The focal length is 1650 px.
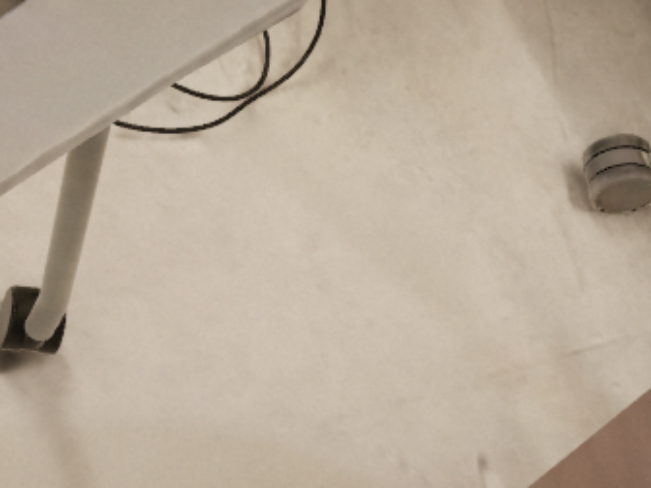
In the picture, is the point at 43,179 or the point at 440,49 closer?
the point at 43,179

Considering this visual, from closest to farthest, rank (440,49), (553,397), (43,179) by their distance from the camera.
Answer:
1. (43,179)
2. (553,397)
3. (440,49)

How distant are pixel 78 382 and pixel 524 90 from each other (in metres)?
0.586

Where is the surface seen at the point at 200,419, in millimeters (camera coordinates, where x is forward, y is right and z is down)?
(1304, -99, 139)

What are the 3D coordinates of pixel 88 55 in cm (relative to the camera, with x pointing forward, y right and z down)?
(60.8, -8.8, -7.0)

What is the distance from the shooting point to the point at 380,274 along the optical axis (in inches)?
56.98

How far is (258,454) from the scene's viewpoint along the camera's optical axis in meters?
1.309

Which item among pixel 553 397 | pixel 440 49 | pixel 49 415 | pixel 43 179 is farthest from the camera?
pixel 440 49

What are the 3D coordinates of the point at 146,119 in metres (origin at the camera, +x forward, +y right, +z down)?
(1.434, -0.157, -0.109)

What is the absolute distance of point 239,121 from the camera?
4.833ft

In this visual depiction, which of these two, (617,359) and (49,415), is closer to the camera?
(49,415)

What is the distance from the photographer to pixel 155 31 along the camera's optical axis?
2.056ft

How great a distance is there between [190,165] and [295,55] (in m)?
0.179

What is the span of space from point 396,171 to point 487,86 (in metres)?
0.163

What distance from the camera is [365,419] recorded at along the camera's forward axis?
1365 mm

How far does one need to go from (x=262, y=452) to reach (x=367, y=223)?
0.258 metres

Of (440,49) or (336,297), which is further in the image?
(440,49)

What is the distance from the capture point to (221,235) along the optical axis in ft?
4.601

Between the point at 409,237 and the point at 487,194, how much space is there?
0.346 ft

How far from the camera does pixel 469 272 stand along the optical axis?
4.880 feet

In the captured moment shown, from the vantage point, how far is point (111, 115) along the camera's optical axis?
601 mm

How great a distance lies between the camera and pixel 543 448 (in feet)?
4.659

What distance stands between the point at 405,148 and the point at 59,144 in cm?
96.7
